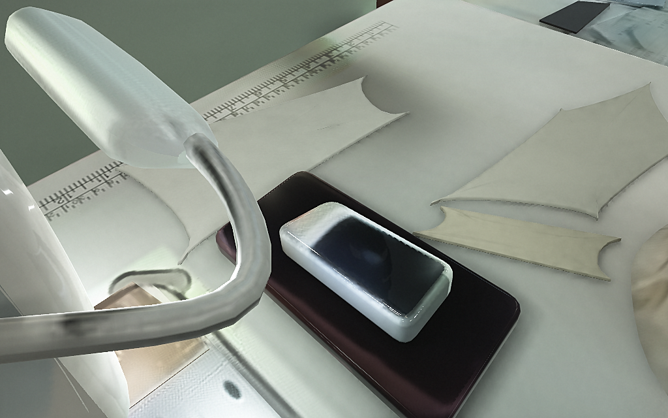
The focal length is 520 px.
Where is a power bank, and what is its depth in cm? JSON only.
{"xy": [363, 277], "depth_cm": 23.5}
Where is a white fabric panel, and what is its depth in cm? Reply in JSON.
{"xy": [589, 160], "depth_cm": 32.1}
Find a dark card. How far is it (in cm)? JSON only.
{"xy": [575, 14], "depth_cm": 49.6}
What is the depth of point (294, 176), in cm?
31.4
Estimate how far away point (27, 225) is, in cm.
8.2
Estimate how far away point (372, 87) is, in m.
0.398
